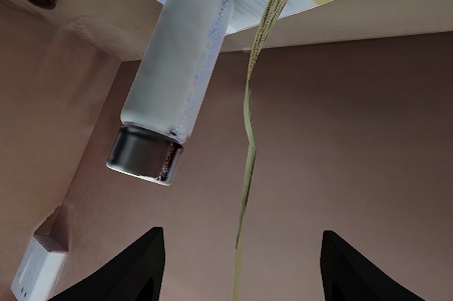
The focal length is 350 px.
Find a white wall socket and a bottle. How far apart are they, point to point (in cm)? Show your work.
White wall socket: at (39, 254), depth ≈ 54.5 cm
Bottle: at (159, 102), depth ≈ 28.9 cm
Offset in the image plane ≈ 33.5 cm
Depth offset = 54.5 - 28.9 = 25.6 cm
Distance = √(offset in the image plane² + depth offset²) = √(33.5² + 25.6²) = 42.2 cm
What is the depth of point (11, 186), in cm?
56.7
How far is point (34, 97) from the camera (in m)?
0.58
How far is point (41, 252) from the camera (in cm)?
54.3
